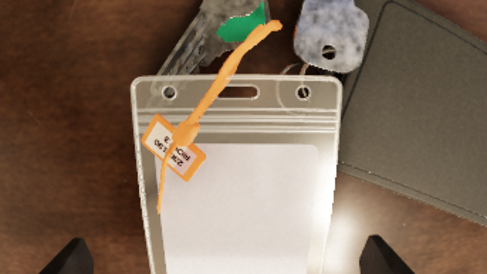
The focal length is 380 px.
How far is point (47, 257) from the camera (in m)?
0.146
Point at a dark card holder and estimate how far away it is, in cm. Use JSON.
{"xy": [457, 121], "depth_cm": 12.1}
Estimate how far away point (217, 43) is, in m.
0.116
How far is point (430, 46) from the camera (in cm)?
11.3
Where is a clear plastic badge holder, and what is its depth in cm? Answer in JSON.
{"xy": [217, 253], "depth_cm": 13.7}
